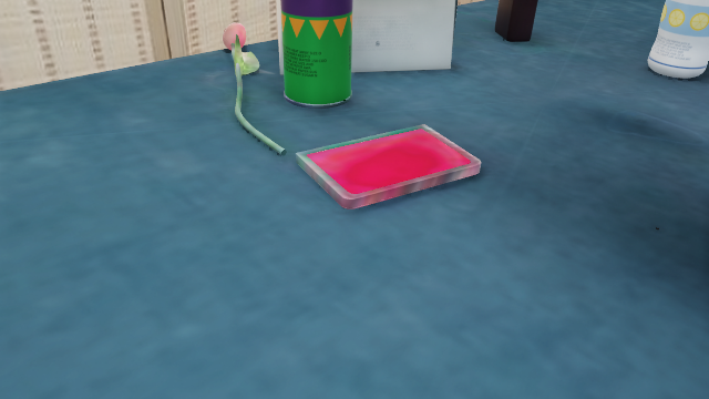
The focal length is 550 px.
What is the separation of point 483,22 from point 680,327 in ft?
2.19

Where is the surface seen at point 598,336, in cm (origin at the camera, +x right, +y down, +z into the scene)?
(13.3, 7.4, 29.7)

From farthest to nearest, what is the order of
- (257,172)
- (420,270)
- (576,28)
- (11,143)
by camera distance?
(576,28) → (11,143) → (257,172) → (420,270)

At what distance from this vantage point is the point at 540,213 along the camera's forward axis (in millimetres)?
400

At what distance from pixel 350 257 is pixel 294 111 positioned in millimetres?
243

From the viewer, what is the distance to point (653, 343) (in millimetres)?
293

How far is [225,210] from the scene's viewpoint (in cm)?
39.4

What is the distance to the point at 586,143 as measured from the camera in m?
0.50

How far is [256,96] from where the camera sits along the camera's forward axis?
580 mm

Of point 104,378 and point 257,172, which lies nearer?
point 104,378

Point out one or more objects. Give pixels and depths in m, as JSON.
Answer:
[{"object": "green chips can", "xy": [308, 85], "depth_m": 0.546}, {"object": "artificial flower", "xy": [242, 63], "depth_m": 0.647}, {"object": "red flat case", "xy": [353, 182], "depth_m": 0.414}]

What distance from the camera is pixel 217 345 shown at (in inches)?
11.23

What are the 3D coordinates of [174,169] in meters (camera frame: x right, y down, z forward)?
(-0.147, -0.025, 0.444)

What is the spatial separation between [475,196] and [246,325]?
206 mm

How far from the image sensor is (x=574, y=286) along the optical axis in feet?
1.09

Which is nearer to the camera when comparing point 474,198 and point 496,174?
point 474,198

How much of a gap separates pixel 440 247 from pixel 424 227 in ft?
0.08

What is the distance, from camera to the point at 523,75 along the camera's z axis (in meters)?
0.66
